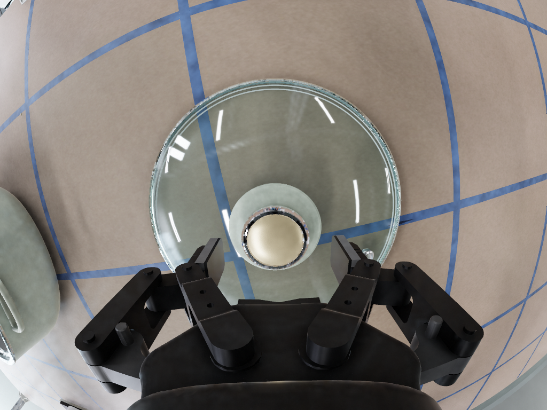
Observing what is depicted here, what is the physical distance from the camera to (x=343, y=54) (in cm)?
18.1

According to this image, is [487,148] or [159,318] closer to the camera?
[159,318]

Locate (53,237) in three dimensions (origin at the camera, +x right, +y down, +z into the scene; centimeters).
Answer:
(-29.0, 4.3, 22.8)

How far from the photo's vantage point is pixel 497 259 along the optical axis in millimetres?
236

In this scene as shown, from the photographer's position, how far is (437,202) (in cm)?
21.5

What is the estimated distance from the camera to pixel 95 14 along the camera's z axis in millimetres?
161

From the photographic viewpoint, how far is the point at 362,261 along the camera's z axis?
0.362 ft

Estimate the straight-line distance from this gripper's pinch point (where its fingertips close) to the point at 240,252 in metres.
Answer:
0.047

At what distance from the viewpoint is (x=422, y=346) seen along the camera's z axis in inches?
2.42

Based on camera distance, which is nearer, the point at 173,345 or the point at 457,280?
the point at 173,345

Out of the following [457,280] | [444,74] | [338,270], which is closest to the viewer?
[338,270]

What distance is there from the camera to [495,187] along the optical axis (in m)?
0.210

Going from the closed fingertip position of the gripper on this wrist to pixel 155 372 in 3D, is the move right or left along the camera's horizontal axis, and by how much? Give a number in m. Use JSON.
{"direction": "left", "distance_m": 0.035}

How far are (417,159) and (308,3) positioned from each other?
0.590 ft

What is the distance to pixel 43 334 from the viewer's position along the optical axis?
0.639 feet

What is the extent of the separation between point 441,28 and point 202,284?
1.010 ft

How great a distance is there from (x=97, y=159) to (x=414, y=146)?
1.036 ft

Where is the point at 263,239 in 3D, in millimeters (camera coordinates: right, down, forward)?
(-7, 23, 163)

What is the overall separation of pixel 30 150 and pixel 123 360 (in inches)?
12.71

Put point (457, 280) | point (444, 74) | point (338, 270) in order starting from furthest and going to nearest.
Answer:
point (457, 280)
point (444, 74)
point (338, 270)

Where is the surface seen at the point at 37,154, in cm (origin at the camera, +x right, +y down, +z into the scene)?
(-29.5, -6.4, 20.0)

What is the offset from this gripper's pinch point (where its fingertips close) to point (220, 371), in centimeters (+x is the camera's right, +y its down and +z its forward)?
(-1.6, 1.5, -10.0)

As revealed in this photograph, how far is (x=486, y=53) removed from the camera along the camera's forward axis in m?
0.168

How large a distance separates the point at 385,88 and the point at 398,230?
138mm

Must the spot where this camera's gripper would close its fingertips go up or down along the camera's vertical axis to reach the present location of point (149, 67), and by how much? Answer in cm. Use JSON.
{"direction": "up", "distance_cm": 15.7}

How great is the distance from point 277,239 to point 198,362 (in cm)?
11.1

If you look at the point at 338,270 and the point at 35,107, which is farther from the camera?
the point at 35,107
